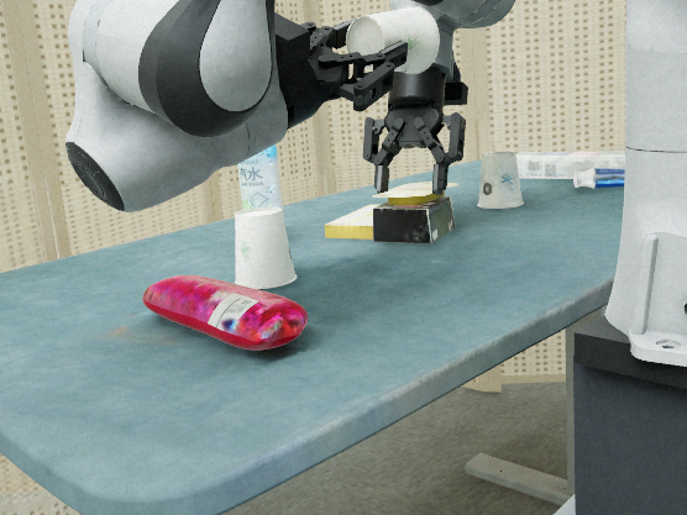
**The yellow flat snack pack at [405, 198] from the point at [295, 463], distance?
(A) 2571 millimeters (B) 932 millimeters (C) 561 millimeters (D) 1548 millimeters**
C

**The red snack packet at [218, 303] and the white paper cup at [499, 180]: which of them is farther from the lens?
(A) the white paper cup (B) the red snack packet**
A

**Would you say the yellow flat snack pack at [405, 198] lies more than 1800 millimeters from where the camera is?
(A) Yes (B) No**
B

